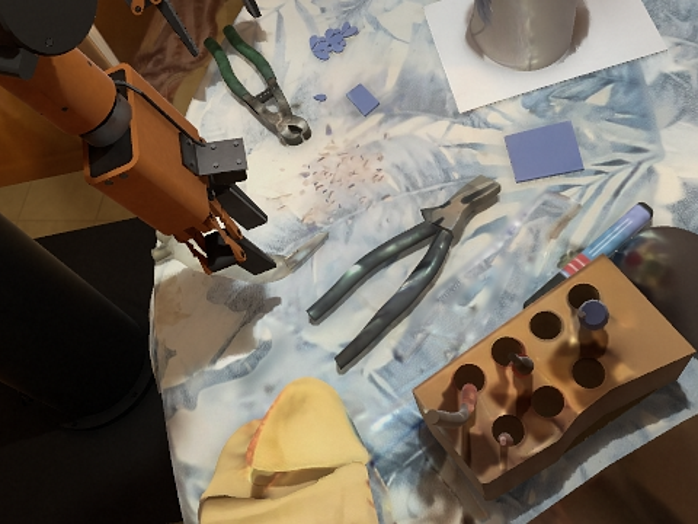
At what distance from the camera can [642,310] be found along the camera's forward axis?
546mm

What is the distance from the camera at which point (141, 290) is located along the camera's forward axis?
1156 millimetres

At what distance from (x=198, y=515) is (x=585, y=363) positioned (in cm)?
31.5

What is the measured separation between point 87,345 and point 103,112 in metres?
0.561

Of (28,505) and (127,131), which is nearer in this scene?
(127,131)

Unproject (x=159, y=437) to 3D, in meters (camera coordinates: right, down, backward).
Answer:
(-0.251, 0.232, -1.044)

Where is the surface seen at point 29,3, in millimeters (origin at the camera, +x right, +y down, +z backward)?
(-134, -109, -334)

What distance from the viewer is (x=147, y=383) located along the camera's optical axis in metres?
1.071

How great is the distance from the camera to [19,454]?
108.1 cm

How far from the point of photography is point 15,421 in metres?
1.106

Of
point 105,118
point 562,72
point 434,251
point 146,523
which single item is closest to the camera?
point 105,118

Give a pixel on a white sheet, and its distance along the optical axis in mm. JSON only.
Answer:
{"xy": [592, 42], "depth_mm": 747}

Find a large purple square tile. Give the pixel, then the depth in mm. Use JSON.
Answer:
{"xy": [537, 153], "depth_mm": 705}

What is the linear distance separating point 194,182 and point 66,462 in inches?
26.42

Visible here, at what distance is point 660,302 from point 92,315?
67.0 centimetres

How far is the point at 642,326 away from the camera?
0.541 m

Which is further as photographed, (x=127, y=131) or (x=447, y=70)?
(x=447, y=70)

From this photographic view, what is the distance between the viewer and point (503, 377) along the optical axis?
547 mm

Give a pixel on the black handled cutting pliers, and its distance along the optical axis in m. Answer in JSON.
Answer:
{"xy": [470, 198], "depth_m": 0.681}

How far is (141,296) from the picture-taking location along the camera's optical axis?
3.776ft
